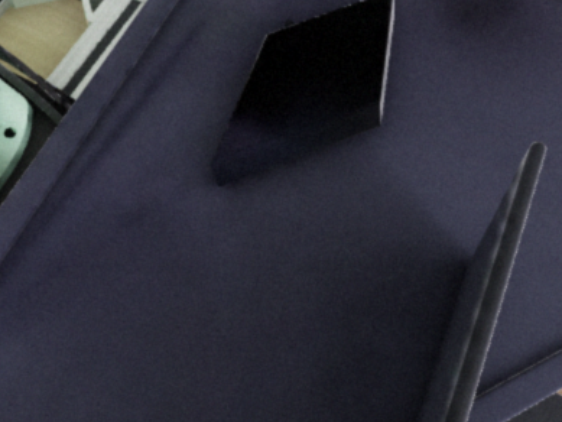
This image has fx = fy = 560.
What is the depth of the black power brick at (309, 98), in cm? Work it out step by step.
Physical size ~ 7.5 cm
Edge pixels: (283, 29), (327, 145)
Size in the image = sqrt((327 - 283)**2 + (145 - 29)**2) = 124 px
Depth = focal length * physical size / size in the image = 560 * 7.5 / 124 = 33.9 cm
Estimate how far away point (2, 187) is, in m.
0.382
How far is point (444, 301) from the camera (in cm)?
30.1
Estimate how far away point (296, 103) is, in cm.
31.5
